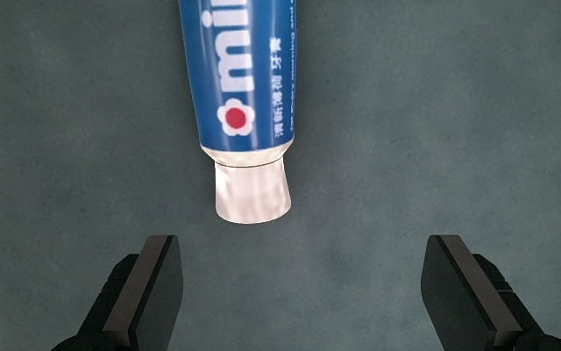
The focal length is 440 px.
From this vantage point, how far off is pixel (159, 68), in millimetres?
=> 185 millimetres or so.
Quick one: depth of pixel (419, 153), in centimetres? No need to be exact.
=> Estimated at 20 centimetres.
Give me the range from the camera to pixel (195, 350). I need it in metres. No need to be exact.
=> 0.25 metres from the camera.
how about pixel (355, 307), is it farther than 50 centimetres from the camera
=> no
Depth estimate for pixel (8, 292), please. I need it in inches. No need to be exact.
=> Roughly 9 inches from the viewpoint.
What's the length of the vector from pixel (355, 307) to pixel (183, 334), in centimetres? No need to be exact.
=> Estimated: 9 centimetres.
